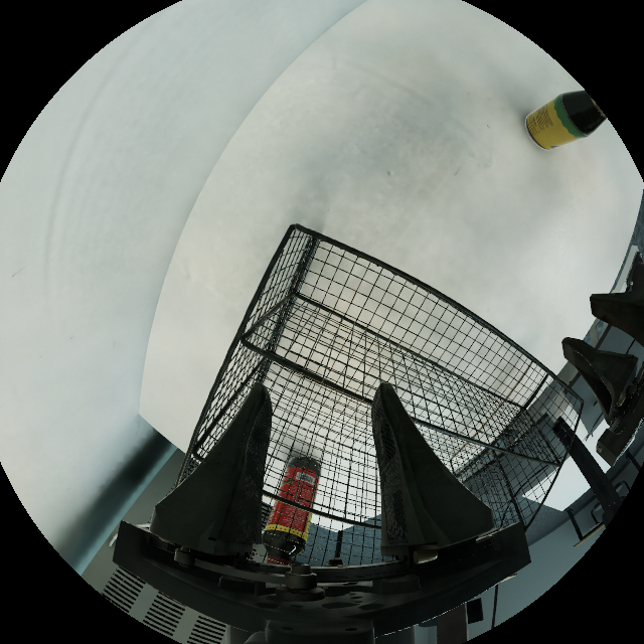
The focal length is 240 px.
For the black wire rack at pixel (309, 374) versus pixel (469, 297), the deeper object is pixel (469, 297).
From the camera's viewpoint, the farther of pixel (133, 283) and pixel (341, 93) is pixel (133, 283).
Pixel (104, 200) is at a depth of 13.3 centimeters.
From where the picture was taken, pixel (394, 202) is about 23.3 centimeters away.
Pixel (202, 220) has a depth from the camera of 27.0 centimeters.
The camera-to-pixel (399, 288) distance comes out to 26.3 centimeters.
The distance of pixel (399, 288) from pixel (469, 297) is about 8.9 centimeters.
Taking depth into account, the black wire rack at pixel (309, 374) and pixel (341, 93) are 30.7 centimeters apart.
